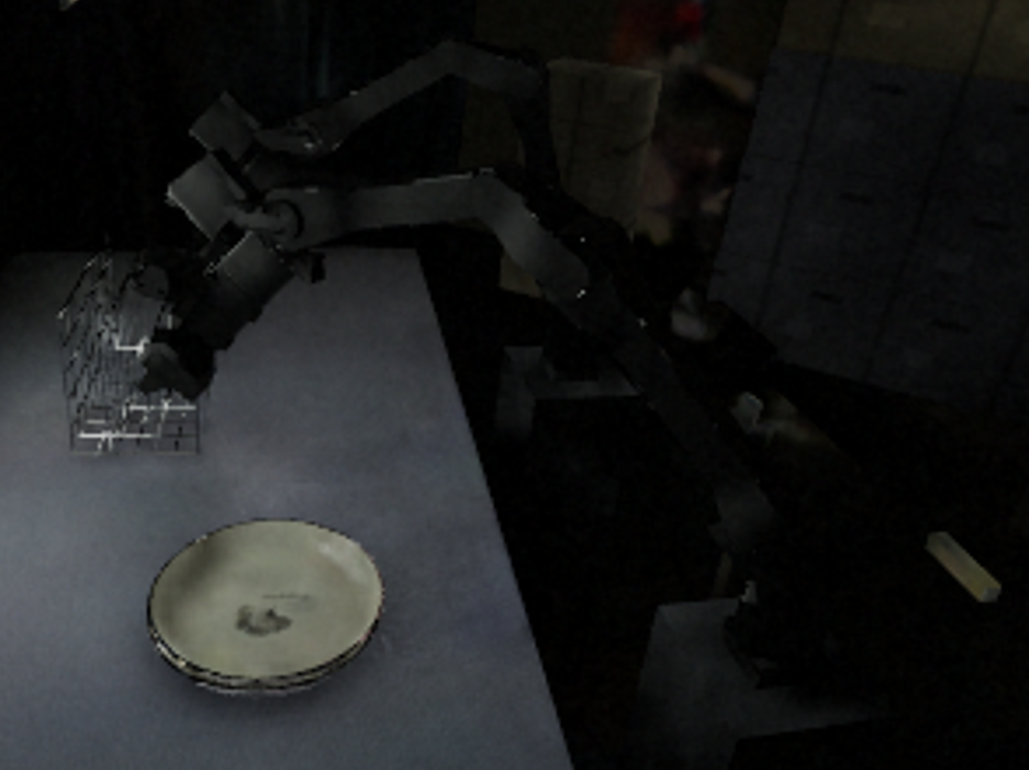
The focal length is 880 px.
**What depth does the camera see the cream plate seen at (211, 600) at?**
about 0.703 metres

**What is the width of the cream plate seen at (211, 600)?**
about 0.181 metres

